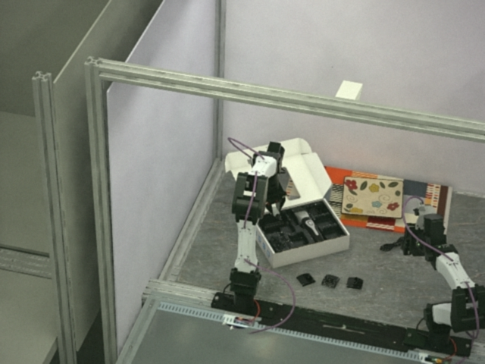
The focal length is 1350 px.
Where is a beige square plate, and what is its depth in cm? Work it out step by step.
Position in the image: (385, 196)
Edges: (342, 194), (402, 200)
Span in the image = √((402 - 342)² + (200 - 194)²) = 60 px
Physical span ≈ 20.6 cm
Depth = focal length · physical span / span in the image = 1350 · 20.6 / 60 = 463.5 cm
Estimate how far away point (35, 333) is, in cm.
412.7
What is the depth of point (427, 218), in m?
4.003
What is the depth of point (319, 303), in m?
4.244
